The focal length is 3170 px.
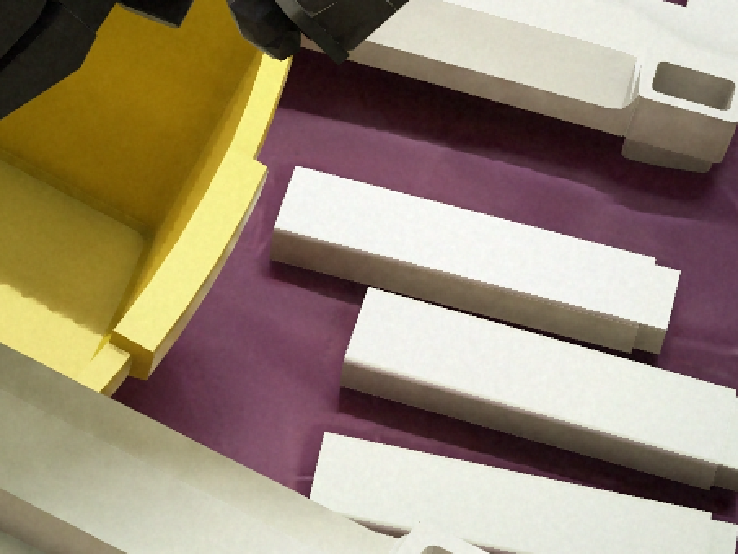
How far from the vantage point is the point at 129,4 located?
72.1cm

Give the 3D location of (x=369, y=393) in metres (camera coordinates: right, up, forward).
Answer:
(0.000, -0.046, 1.248)

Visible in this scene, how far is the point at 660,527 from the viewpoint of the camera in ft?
3.935

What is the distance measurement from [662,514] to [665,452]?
3.2cm

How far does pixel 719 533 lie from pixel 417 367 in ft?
0.437

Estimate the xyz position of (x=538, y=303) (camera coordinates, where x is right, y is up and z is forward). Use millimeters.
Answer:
(67, -11, 1258)

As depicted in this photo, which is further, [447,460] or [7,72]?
[447,460]

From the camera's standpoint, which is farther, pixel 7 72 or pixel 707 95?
pixel 707 95

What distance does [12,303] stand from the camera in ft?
4.110

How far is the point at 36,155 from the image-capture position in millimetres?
1282

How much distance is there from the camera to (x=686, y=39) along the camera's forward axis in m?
1.329

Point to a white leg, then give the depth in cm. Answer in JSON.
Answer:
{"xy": [603, 426], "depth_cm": 122.8}

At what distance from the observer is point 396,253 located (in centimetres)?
126.3

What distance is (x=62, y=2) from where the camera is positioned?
0.674 m

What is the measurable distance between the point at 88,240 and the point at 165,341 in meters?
0.197

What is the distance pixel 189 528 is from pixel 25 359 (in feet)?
0.224

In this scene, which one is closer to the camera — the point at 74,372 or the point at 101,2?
the point at 101,2

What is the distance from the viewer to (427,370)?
123.5 cm
